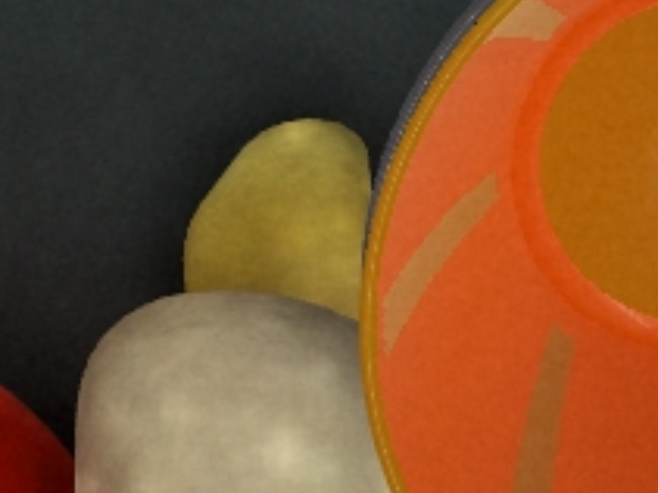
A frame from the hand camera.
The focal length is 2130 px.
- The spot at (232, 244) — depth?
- ~25 centimetres.
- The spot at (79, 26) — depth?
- ~27 centimetres.
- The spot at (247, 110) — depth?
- ~28 centimetres.
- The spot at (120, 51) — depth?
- ~27 centimetres.
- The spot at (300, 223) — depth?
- ~25 centimetres.
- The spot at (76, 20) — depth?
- ~27 centimetres.
